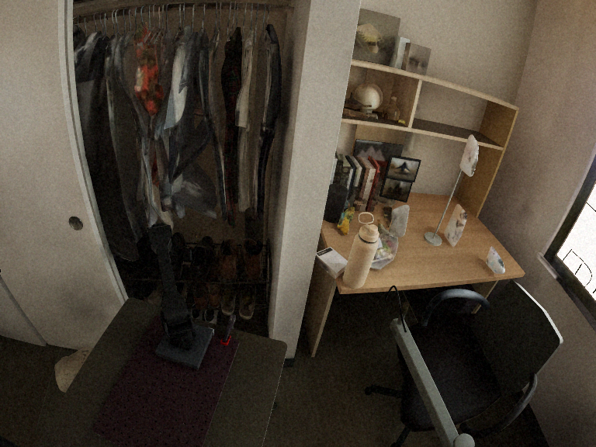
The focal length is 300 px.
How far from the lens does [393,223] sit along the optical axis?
1322mm

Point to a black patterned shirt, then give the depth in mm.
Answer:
[231,207], 1203 mm

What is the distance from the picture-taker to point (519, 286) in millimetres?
1017

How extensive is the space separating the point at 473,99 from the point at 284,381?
200.5 centimetres

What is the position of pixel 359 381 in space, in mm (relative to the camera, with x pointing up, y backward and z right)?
(-914, -1552, 357)

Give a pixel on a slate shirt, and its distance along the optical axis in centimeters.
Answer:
(202, 59), 83.3 centimeters

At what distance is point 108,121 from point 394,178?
1364mm

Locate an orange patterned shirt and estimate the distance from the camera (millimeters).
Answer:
[149,94], 844 millimeters

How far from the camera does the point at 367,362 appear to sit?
1661 mm

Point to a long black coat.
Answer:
[105,168]

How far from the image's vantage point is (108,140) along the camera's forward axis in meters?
0.83

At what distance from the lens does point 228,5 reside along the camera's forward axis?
0.88m

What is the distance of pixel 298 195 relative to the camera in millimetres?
943

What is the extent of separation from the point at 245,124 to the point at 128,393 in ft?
3.04

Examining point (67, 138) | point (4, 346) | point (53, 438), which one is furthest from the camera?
point (4, 346)

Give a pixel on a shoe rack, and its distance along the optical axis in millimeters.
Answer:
[270, 265], 1398 millimeters

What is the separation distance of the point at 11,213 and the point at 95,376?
0.75 metres

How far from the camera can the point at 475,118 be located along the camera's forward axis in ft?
5.24

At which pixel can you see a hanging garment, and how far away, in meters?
(161, 131), 0.942 meters

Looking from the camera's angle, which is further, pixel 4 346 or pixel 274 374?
pixel 4 346

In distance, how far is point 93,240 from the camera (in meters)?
0.96

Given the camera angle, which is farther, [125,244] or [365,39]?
[365,39]

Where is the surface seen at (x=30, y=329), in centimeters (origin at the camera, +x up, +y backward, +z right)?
(-63.4, -121.5, -160.0)
